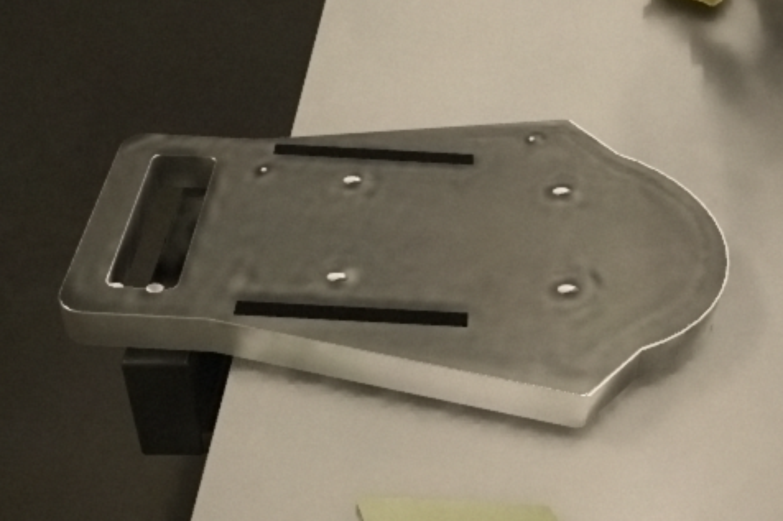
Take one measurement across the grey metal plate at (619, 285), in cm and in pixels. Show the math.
Physical size ≈ 28.2 cm
Edges: (57, 297), (726, 275)
Size in the image = sqrt((726 - 57)^2 + (297 - 275)^2) = 669 px
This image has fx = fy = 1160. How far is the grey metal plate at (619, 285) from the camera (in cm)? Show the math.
Depth = focal length * physical size / size in the image = 1160 * 28.2 / 669 = 48.9 cm
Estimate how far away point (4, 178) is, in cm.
157.1
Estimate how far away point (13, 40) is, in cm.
182.8
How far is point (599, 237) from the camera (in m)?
0.517
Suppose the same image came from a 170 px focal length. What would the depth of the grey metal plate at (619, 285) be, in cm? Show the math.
Depth = focal length * physical size / size in the image = 170 * 28.2 / 669 = 7.2 cm
